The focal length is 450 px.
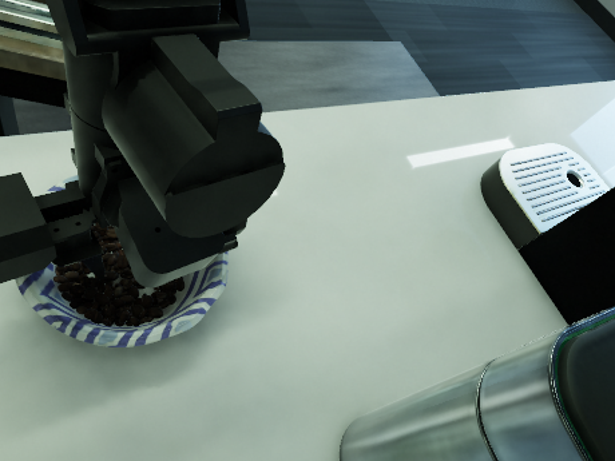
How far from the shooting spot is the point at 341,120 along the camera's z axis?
22.28 inches

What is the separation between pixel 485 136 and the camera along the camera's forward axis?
0.670m

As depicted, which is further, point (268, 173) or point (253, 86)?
point (253, 86)

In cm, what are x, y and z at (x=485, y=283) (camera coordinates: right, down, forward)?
(20.1, 6.0, 51.3)

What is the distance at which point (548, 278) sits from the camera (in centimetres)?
53.5

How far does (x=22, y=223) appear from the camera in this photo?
0.801ft

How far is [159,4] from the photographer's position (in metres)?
0.176

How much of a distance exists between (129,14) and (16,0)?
20.46 inches

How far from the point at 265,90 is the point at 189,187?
1.770m

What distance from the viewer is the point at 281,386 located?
14.40 inches

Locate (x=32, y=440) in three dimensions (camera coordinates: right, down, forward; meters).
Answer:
(-0.176, 0.134, 0.288)

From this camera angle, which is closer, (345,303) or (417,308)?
(345,303)

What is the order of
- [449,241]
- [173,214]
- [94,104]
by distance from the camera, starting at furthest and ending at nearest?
[449,241]
[94,104]
[173,214]

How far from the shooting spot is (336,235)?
0.468m

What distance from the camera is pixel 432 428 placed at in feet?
0.839

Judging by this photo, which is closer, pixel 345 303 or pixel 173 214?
pixel 173 214

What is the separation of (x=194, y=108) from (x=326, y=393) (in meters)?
0.283

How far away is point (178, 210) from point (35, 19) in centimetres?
52.7

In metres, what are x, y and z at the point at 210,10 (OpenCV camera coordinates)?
(-0.041, -0.092, 0.188)

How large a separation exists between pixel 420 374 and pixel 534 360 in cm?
22.6

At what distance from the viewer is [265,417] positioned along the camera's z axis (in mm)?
349

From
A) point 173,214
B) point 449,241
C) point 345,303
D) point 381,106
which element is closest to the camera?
point 173,214

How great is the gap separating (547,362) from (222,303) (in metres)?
0.256
